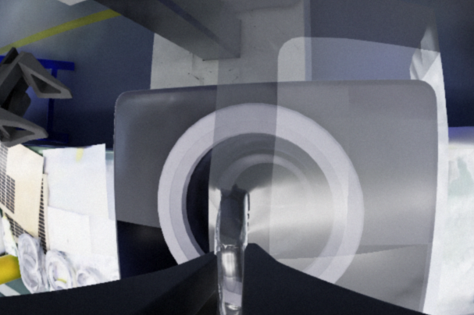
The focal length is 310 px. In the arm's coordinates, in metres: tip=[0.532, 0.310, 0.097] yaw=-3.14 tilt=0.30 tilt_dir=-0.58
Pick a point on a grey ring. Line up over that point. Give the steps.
Grey ring: pixel (176, 229)
Where the gripper would land: (269, 226)
Error right in the picture ≈ -0.035 m
Error up in the picture ≈ 0.002 m
Picture right, in the arm's axes = (cos(yaw), sin(yaw)) = (cos(-3.14), sin(-3.14)) = (-1.000, -0.002)
Picture up, in the arm's axes = (-sin(yaw), cos(yaw)) = (0.002, -1.000)
Move = error right × picture right + error up × picture up = -0.035 × (-1.000, -0.002) + 0.002 × (0.002, -1.000) = (0.035, -0.002) m
Goal = tip + move = (0.532, 0.310) + (0.035, -0.002) = (0.567, 0.308) m
Distance to move = √(0.035² + (-0.002)²) = 0.035 m
Lined up before moving (within 0.02 m)? 0.035 ≥ 0.02, so no
